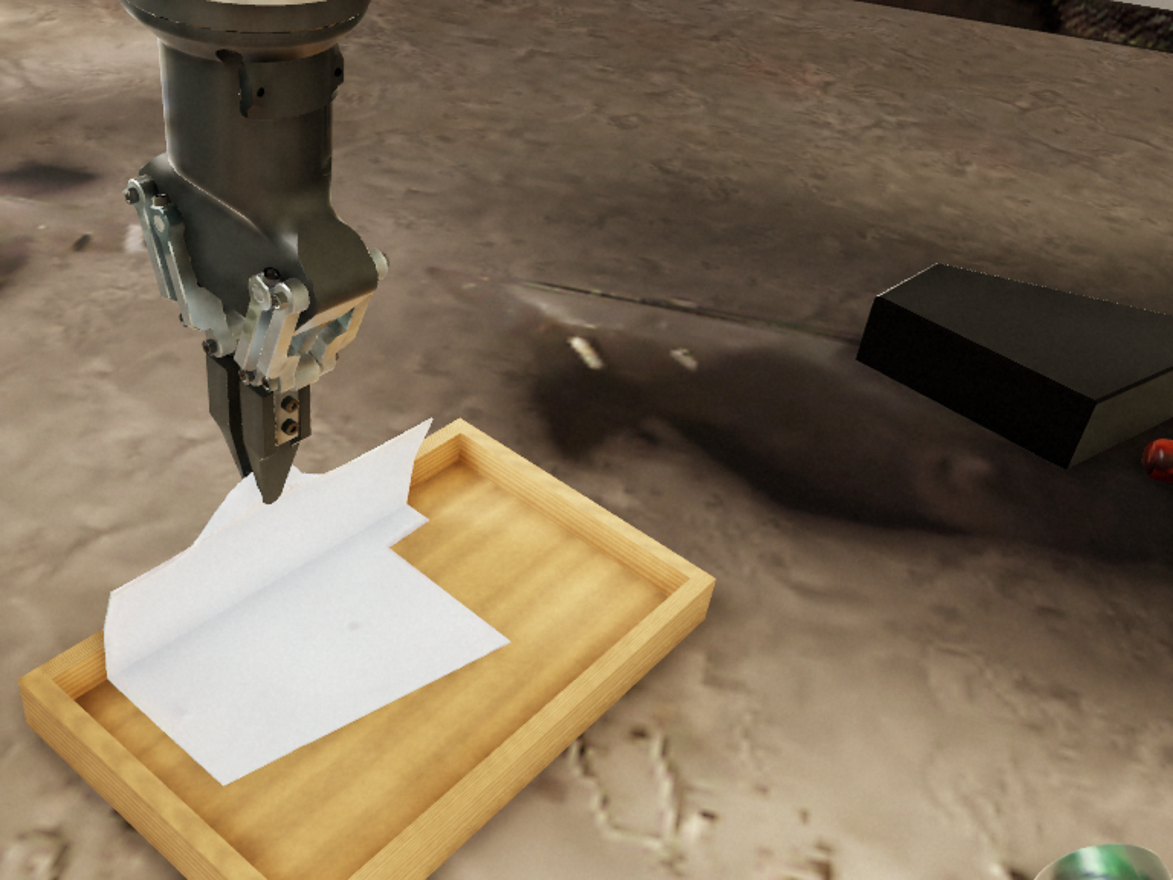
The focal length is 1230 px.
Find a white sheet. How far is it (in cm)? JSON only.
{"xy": [235, 648], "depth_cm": 48.3}
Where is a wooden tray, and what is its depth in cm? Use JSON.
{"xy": [446, 828], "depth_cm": 42.0}
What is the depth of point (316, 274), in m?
0.365
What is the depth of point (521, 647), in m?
0.506
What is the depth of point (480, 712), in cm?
47.7
